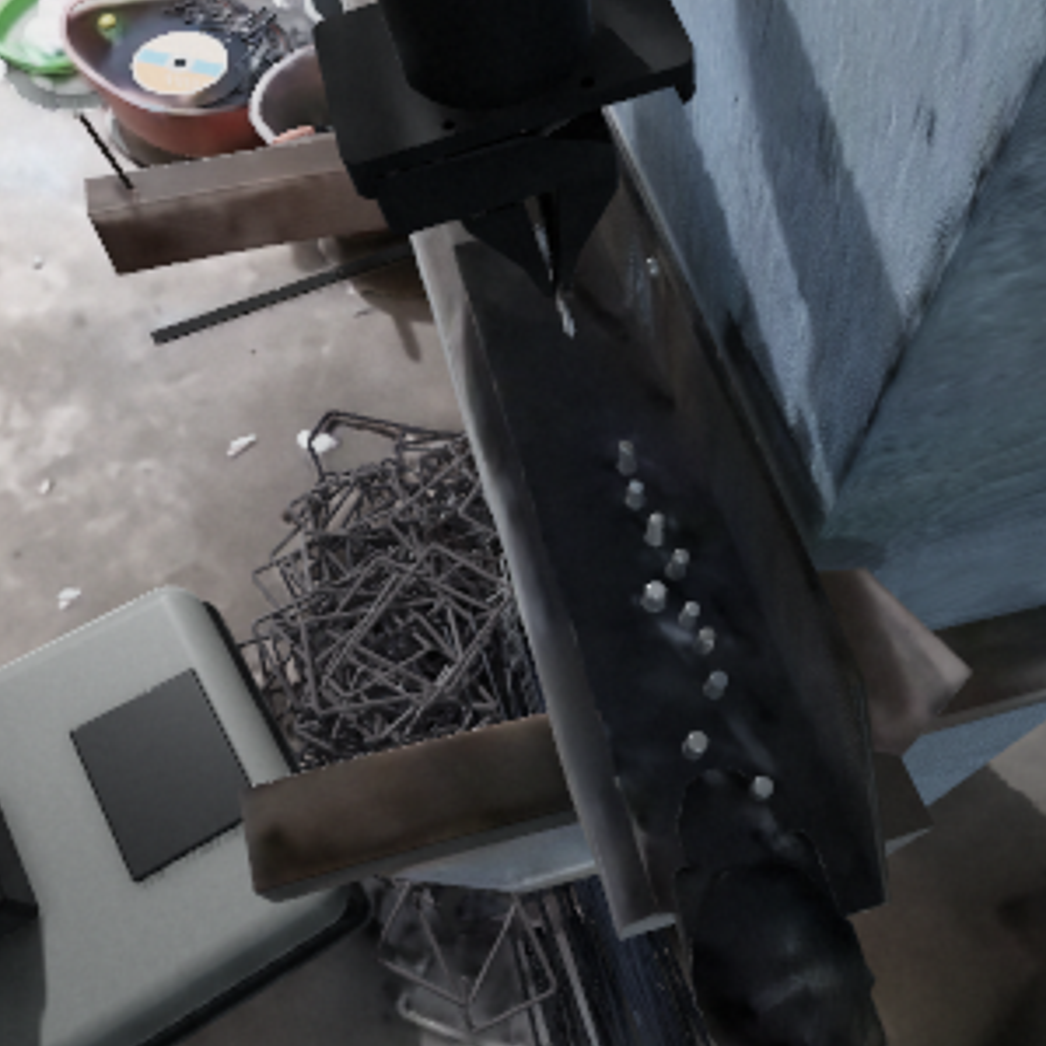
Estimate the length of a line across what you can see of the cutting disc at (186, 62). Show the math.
True size ≈ 22.2 cm
Endpoints: (109, 62), (237, 62)
Size in pixels = 237 - 109 = 128 px
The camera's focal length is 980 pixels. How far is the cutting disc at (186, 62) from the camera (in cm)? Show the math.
Distance from the camera = focal length · true size / size in pixels = 980 · 22.2 / 128 = 170.0 cm
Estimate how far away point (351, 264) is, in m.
1.693
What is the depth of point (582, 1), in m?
0.263
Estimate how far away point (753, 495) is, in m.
0.315
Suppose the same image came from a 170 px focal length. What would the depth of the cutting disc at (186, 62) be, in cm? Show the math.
Distance from the camera = focal length · true size / size in pixels = 170 · 22.2 / 128 = 29.5 cm
